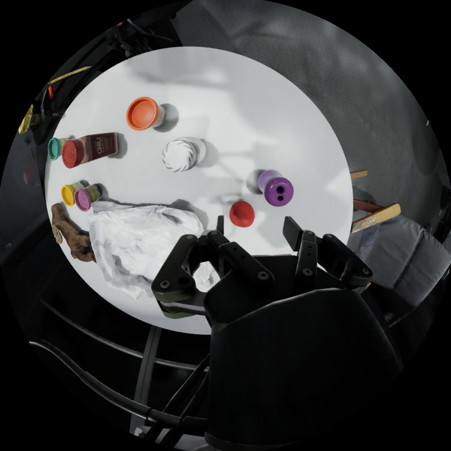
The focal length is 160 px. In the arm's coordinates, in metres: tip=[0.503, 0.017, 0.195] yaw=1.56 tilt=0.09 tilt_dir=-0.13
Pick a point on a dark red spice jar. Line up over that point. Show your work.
Dark red spice jar: at (100, 142)
Where the gripper would land: (244, 188)
Error right in the image ≈ -0.236 m
Error up in the image ≈ 0.108 m
Image right, in the arm's axes = (cos(yaw), sin(yaw)) = (cos(1.56), sin(1.56)) = (0.011, 1.000)
Image up, in the arm's axes = (-sin(yaw), cos(yaw)) = (-1.000, 0.011)
Move = error right * image right + error up * image up = -0.236 * (0.011, 1.000) + 0.108 * (-1.000, 0.011) = (-0.111, -0.235) m
New position = tip + move = (0.503, 0.017) + (-0.111, -0.235) = (0.392, -0.218) m
Length of the move = sqrt((-0.111)^2 + (-0.235)^2) = 0.260 m
Lined up to begin with (within 0.02 m)? 0.260 >= 0.02, so no
